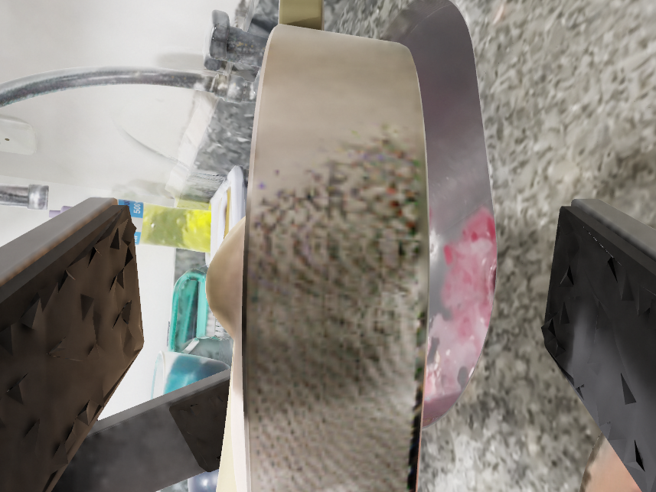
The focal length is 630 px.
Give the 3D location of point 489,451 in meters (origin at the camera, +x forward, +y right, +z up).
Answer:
(0.307, 0.079, -0.101)

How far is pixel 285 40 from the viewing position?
85mm

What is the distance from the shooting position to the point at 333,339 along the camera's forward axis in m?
0.070

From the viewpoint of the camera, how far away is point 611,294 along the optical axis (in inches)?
2.81

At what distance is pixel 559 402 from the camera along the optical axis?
26.6 cm

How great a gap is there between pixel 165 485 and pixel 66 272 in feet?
0.416

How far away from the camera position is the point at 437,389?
0.696m

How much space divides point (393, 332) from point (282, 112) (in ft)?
0.094

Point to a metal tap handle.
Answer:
[209,47]

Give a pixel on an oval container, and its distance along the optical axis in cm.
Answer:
[350, 433], 7.4 cm

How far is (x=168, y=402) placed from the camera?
17.0 cm

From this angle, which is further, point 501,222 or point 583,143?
point 501,222

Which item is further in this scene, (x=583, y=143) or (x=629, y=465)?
(x=583, y=143)

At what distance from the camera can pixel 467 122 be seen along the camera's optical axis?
1.977 ft

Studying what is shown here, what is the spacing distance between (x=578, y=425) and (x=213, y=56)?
43.5 cm

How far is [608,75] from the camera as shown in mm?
263

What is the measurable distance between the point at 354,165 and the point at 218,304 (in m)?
0.025

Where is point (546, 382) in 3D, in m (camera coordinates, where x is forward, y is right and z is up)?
(0.275, 0.096, -0.060)

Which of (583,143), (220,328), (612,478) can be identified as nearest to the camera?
(612,478)
